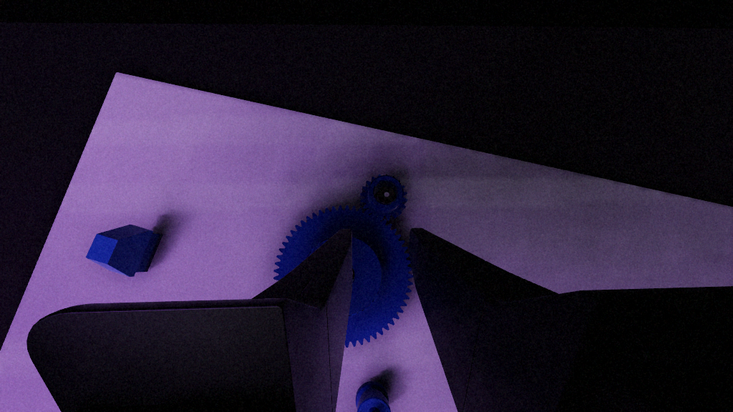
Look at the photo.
distance camera to the point at (666, 84) = 6.8 inches
sensor-to-point at (565, 94) distance = 6.6 inches
range to the point at (152, 252) = 5.4 inches
estimated depth of the point at (580, 125) = 6.5 inches
camera range to the point at (222, 124) = 6.0 inches
the point at (366, 122) depth = 6.4 inches
